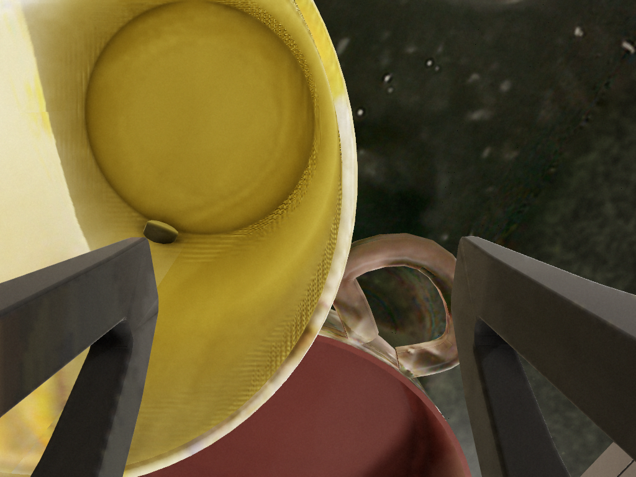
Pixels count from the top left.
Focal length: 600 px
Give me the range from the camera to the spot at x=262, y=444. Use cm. 37.7cm
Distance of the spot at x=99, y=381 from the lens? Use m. 0.084m
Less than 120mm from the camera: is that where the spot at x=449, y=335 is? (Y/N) N
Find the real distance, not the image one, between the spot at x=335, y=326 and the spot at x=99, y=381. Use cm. 22.7cm
